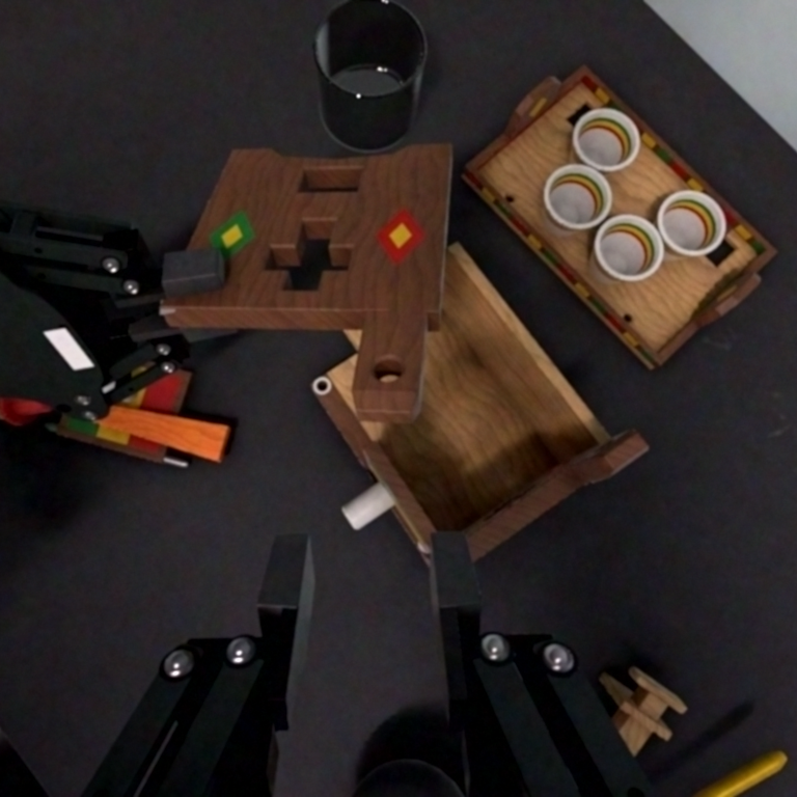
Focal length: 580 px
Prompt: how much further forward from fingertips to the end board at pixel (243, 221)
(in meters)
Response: The end board at pixel (243, 221): 0.138 meters.

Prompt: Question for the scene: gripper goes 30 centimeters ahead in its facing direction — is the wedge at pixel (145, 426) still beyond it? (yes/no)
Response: no

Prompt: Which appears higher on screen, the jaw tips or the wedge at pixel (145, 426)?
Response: In the picture, the wedge at pixel (145, 426) appears higher than the jaw tips.

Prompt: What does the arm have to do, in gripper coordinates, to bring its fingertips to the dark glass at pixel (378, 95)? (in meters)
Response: In the end effector's own frame, reaching the dark glass at pixel (378, 95) takes a move of 0.002 meters to the right, 0.076 meters up and 0.274 meters forward.

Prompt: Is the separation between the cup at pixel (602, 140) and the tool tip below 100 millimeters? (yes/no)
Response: no

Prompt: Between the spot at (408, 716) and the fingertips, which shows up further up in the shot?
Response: The fingertips are further up in the shot.

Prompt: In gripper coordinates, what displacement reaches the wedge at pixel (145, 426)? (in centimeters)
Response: The fingertips will meet the wedge at pixel (145, 426) after a gripper-frame move of 13.1 centimeters to the left, 8.8 centimeters down and 19.0 centimeters forward.

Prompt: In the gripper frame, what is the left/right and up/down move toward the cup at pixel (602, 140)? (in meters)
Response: The gripper should go 0.143 meters to the right and 0.049 meters up.

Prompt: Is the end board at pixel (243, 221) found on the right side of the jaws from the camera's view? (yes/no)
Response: no

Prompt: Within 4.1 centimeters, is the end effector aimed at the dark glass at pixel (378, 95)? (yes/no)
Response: no

